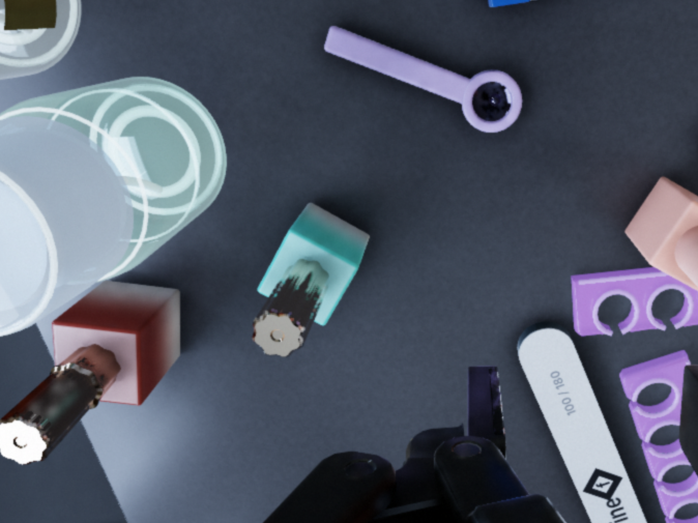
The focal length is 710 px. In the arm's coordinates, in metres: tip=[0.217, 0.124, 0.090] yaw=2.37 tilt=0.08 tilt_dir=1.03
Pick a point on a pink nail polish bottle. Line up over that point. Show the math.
Pink nail polish bottle: pixel (648, 225)
Spot straight below the gripper: (535, 250)
Gap right in the image ≈ 0.038 m
Gap up in the image ≈ 0.015 m
Image right, in the arm's axes = (cos(yaw), sin(yaw)) = (cos(2.37), sin(2.37)) = (-0.717, 0.697)
Image up, in the arm's axes = (-sin(yaw), cos(yaw)) = (-0.697, -0.717)
Move = gap right × image right + gap up × image up = 0.038 × (-0.717, 0.697) + 0.015 × (-0.697, -0.717) = (-0.038, 0.016) m
New position = tip + move = (0.217, 0.124) + (-0.038, 0.016) = (0.179, 0.140) m
Distance to move = √((-0.038)² + 0.016²) = 0.041 m
Already lined up (within 0.02 m)? 0.041 ≥ 0.02, so no
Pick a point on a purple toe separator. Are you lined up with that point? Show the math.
Purple toe separator: pixel (674, 365)
Spot straight below the gripper: (535, 250)
Gap right in the image ≈ 0.056 m
Gap up in the image ≈ -0.047 m
Image right, in the arm's axes = (cos(yaw), sin(yaw)) = (cos(2.37), sin(2.37)) = (-0.717, 0.697)
Image up, in the arm's axes = (-sin(yaw), cos(yaw)) = (-0.697, -0.717)
Move = gap right × image right + gap up × image up = 0.056 × (-0.717, 0.697) + (-0.047) × (-0.697, -0.717) = (-0.007, 0.073) m
New position = tip + move = (0.217, 0.124) + (-0.007, 0.073) = (0.210, 0.197) m
Distance to move = √((-0.007)² + 0.073²) = 0.073 m
Lined up (within 0.02 m)? 0.073 ≥ 0.02, so no
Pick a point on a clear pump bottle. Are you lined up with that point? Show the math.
Clear pump bottle: pixel (136, 144)
Spot straight below the gripper: (535, 250)
Gap right in the image ≈ -0.118 m
Gap up in the image ≈ 0.057 m
Image right, in the arm's axes = (cos(yaw), sin(yaw)) = (cos(2.37), sin(2.37)) = (-0.717, 0.697)
Image up, in the arm's axes = (-sin(yaw), cos(yaw)) = (-0.697, -0.717)
Move = gap right × image right + gap up × image up = -0.118 × (-0.717, 0.697) + 0.057 × (-0.697, -0.717) = (0.045, -0.123) m
New position = tip + move = (0.217, 0.124) + (0.045, -0.123) = (0.262, 0.001) m
Distance to move = √(0.045² + (-0.123)²) = 0.131 m
Lined up (within 0.02 m)? 0.131 ≥ 0.02, so no
